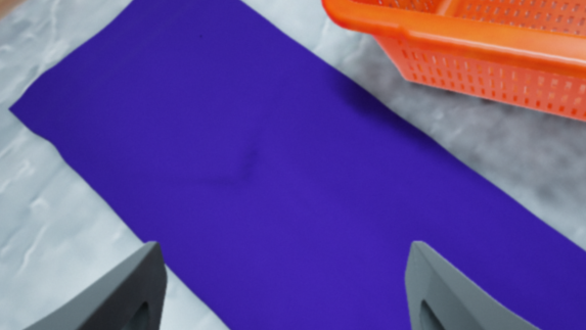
How far does the surface at (427, 294) lie from the point of view of this shot? -> 9.6 cm
How far does the surface at (1, 182) lie from the point of view of this shot? -> 39.3 cm
How far does the surface at (396, 187) lie from the point of view of this shot? -> 32.4 cm
How far does the surface at (377, 160) lie from the point of view of this shot? -> 33.4 cm
How far does the surface at (201, 103) lie from the point of view of this shot? -> 37.8 cm
How far does the surface at (540, 281) lie from the point of view of this shot? -> 28.4 cm
Camera distance of the surface at (528, 63)? -> 21.1 cm
